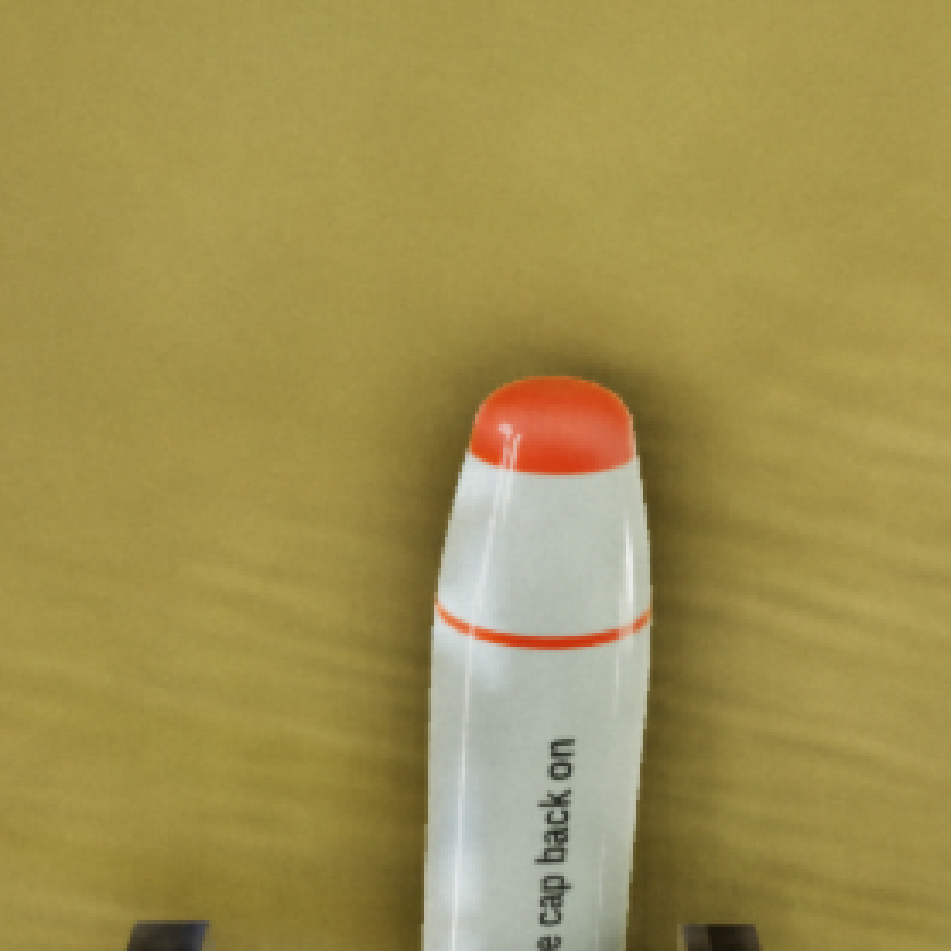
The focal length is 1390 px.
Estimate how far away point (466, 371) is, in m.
0.122
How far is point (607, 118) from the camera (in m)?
0.110
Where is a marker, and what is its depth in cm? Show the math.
Position in the image: (504, 853)
Edge pixels: (427, 766), (639, 773)
Size in pixels = √((639 − 427)² + (773 − 766)²) = 212 px
True size ≈ 2.0 cm
Distance = focal length × true size / size in pixels = 1390 × 2.0 / 212 = 13.1 cm
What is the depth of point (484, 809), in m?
0.129
